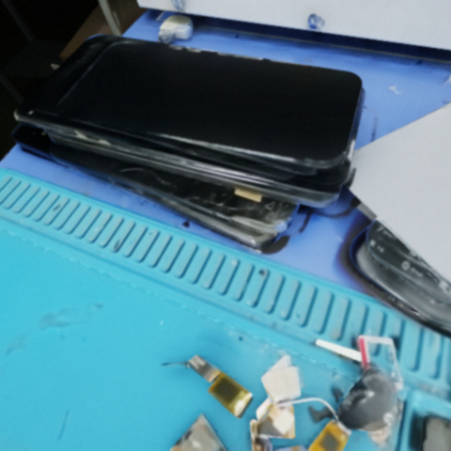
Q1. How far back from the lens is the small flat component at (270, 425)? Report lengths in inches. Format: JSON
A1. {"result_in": 3.6}

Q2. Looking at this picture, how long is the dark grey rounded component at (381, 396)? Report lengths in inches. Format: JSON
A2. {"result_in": 0.7}

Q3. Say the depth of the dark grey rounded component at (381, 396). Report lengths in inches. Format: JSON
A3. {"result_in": 3.5}

